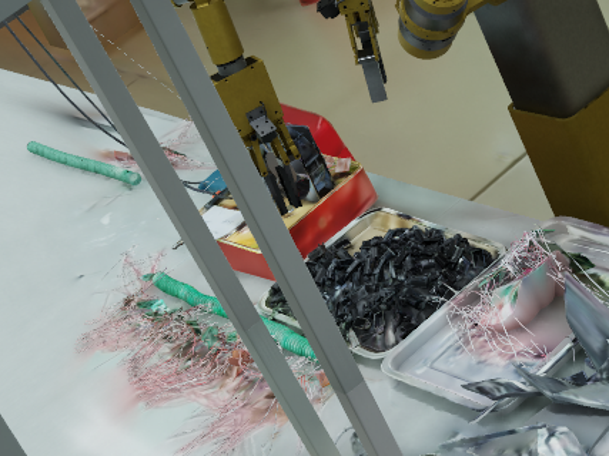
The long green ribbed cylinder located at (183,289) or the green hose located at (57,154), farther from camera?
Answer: green hose
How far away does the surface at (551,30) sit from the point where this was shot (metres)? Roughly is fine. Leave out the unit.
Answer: 3.0
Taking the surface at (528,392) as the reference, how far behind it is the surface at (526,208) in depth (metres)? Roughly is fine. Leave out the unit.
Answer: 2.0
